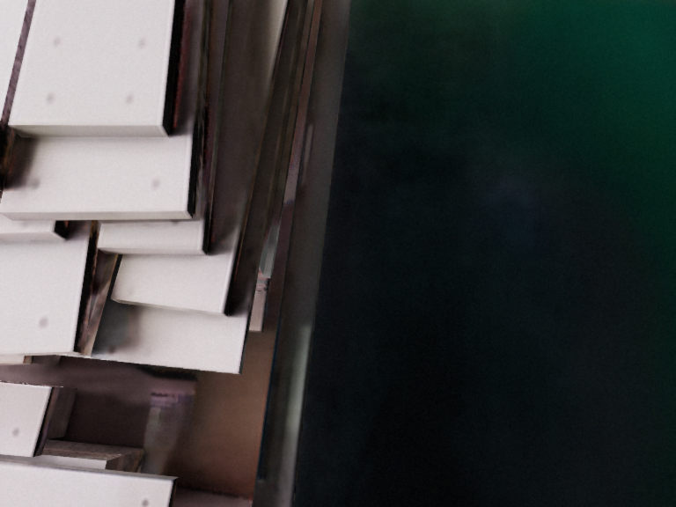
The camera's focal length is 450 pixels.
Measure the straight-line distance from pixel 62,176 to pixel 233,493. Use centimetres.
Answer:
47.8
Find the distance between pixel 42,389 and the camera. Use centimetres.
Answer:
51.6
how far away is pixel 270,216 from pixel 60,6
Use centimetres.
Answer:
28.8
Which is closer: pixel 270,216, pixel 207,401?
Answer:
pixel 270,216
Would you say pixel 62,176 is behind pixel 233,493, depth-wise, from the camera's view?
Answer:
No
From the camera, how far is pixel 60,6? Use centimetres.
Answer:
40.0
